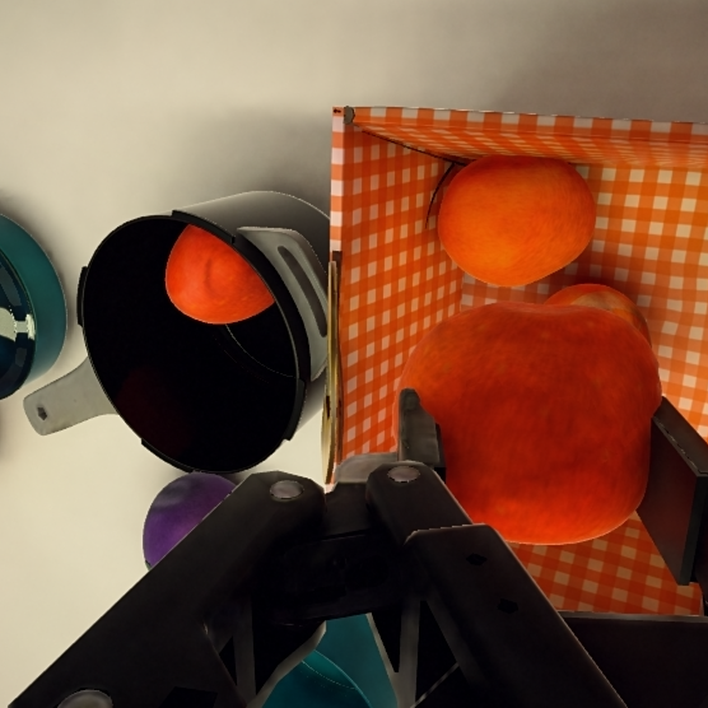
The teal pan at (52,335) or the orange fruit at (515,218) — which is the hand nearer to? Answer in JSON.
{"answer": "orange fruit"}
